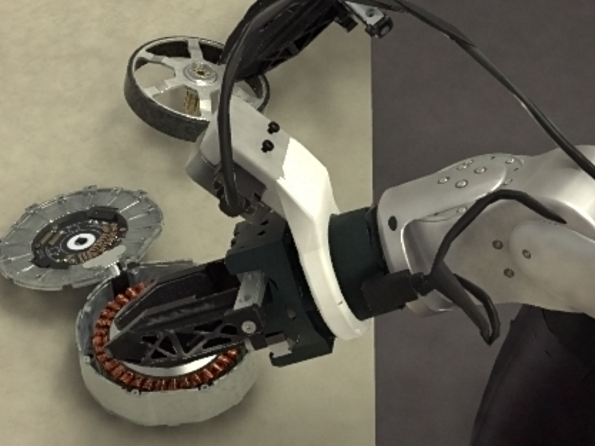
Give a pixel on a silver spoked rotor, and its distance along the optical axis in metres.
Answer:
(200, 67), 0.974 metres

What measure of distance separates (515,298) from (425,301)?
39 millimetres

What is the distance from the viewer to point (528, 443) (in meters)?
1.220

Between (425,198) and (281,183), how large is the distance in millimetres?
63

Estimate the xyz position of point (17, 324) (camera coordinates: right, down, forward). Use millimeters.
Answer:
(-151, 55, 894)

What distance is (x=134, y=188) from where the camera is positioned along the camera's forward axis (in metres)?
0.969

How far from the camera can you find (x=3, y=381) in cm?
86.6

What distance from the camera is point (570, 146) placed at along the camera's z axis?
0.688m

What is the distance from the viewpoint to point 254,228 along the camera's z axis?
753 millimetres

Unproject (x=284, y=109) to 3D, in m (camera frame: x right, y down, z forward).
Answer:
(-0.008, -0.070, 1.016)

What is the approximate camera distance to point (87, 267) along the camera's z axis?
34.61 inches

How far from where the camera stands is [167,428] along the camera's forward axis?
841 mm

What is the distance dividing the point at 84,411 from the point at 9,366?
0.173 feet

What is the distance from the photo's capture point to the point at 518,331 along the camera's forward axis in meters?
1.208

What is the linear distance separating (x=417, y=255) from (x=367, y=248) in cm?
2.3
